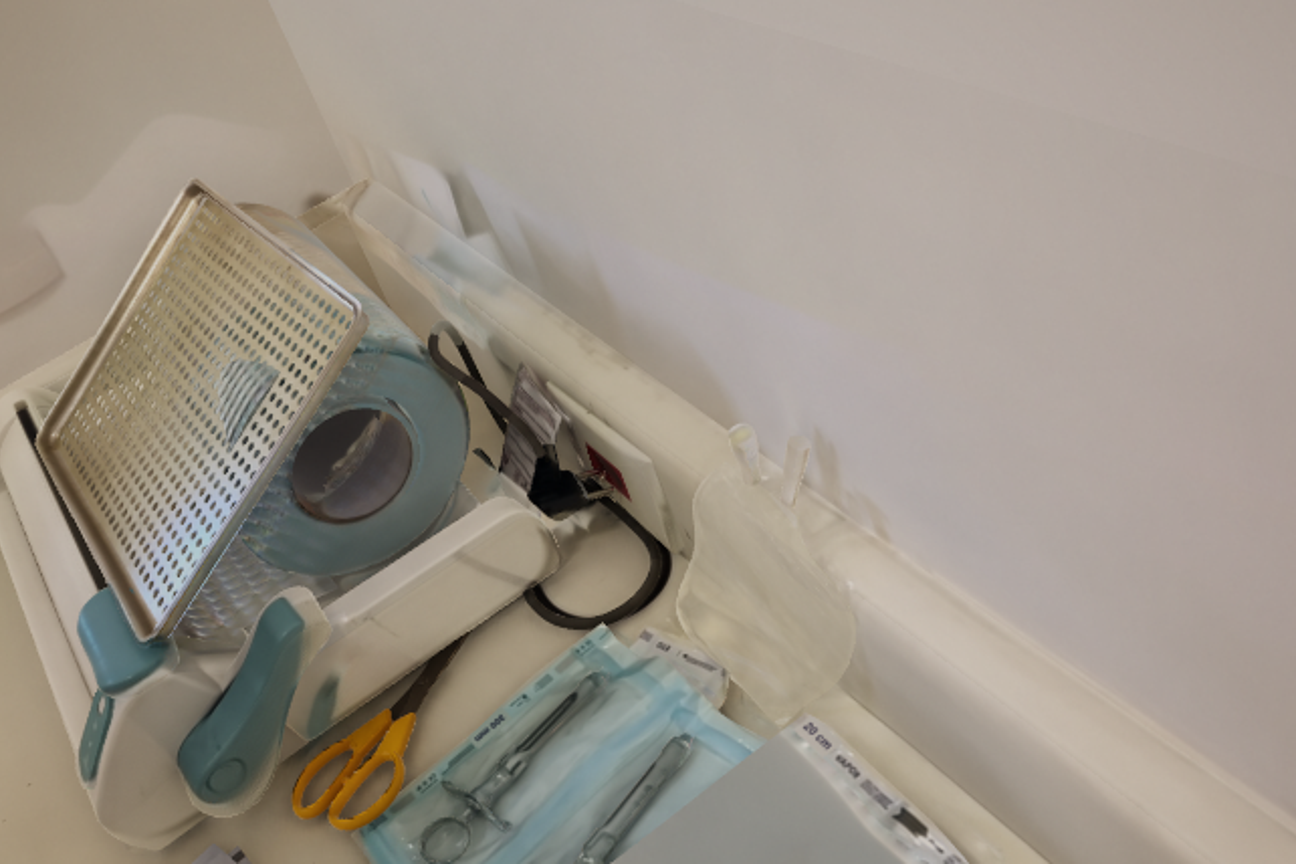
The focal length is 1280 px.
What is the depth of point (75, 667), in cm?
78.1
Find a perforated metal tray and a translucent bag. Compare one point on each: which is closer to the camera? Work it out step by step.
Perforated metal tray: at (95, 527), depth ~ 80.6 cm
Translucent bag: at (780, 638), depth ~ 66.5 cm
Comparison: 66.5 < 80.6
Closer to the camera: translucent bag
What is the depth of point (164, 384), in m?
0.829
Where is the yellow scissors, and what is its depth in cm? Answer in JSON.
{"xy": [364, 735], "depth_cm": 75.2}
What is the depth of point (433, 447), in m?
0.815
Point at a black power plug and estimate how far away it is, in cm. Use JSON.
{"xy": [552, 485], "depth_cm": 81.1}
